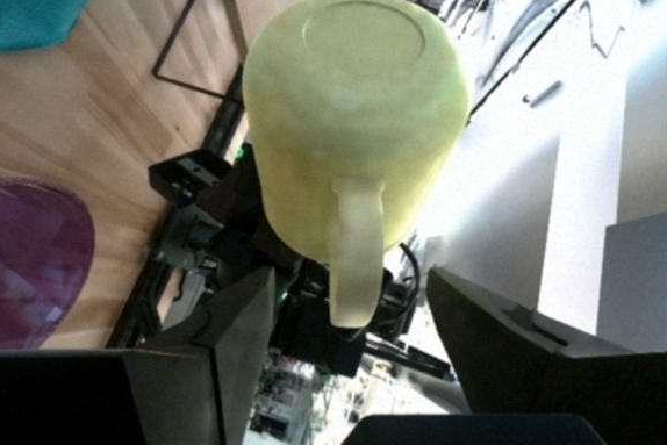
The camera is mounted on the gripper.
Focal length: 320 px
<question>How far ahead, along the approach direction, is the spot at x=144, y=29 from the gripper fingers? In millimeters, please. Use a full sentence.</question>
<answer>Measured along the approach axis, the fingertips are short of the spot at x=144, y=29 by 319 mm.</answer>
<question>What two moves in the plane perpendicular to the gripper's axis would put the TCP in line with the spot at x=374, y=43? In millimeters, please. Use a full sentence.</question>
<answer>The alignment correction needed for the spot at x=374, y=43 in the end effector's frame is 7 mm right and 76 mm up.</answer>
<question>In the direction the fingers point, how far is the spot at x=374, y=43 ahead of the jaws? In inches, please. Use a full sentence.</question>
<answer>For the fingertips to be even with the spot at x=374, y=43, the arm must advance 0.5 in.</answer>
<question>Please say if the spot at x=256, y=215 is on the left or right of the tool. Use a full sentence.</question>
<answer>Relative to the gripper, the spot at x=256, y=215 is on the left.</answer>
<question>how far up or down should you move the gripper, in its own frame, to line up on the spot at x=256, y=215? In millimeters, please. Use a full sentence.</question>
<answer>The up/down offset of the spot at x=256, y=215 from the tool axis, in the tool frame, is 13 mm down.</answer>
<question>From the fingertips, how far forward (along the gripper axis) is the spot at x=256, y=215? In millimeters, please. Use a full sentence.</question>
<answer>To be level with the spot at x=256, y=215, the gripper must still advance 111 mm.</answer>
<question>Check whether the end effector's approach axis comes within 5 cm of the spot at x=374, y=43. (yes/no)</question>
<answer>No.</answer>
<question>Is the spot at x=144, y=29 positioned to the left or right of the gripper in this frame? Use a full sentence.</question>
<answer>Relative to my fingers, the spot at x=144, y=29 is on my left.</answer>
